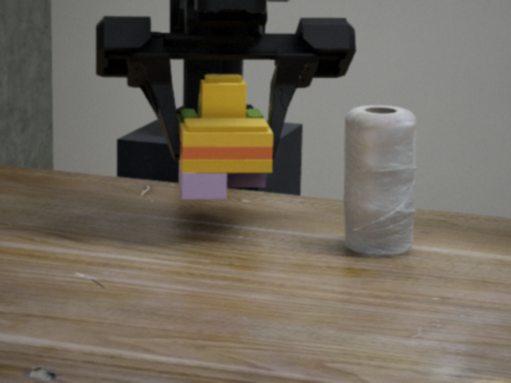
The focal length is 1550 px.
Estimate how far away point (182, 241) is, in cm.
111.1
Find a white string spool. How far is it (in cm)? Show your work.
Position in the image: (372, 164)
Edge pixels: (379, 255), (381, 105)
Span in the image = sqrt((381 - 379)**2 + (255 - 105)**2) = 150 px
Physical span ~ 10.6 cm
Distance from the camera = focal length * physical span / span in the image = 1550 * 10.6 / 150 = 109.5 cm
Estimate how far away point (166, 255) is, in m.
1.08
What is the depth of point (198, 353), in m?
0.89
